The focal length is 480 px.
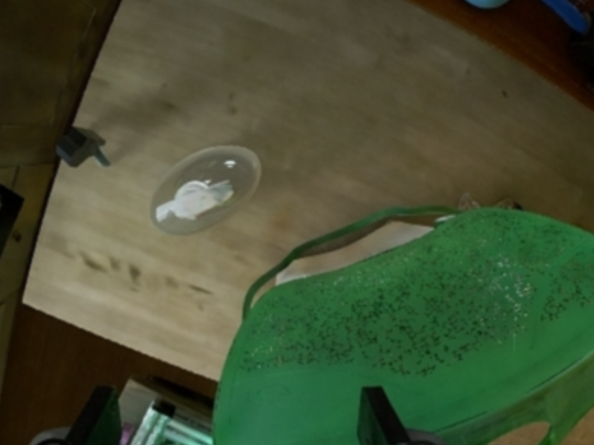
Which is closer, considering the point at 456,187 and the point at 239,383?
the point at 239,383

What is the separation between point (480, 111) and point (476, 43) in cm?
9.4

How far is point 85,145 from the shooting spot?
0.471 metres

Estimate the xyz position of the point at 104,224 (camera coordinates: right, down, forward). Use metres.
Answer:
(-0.247, -0.001, 0.578)

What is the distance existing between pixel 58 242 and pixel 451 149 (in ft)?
1.749

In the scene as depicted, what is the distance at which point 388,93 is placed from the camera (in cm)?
58.7

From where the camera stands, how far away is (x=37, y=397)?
1510 millimetres

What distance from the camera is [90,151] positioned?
0.497 metres

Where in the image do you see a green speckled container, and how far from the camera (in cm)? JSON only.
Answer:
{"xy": [496, 394], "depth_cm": 18.8}

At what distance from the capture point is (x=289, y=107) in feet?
1.898

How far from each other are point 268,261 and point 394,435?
0.484 m

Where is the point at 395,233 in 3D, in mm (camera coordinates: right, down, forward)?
(110, 11, 523)

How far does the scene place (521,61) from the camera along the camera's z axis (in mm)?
448

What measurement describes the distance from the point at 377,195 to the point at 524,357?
1.369 feet

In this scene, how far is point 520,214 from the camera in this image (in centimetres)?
32.7

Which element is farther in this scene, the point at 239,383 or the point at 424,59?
the point at 424,59

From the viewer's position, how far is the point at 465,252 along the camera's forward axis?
29.1 centimetres
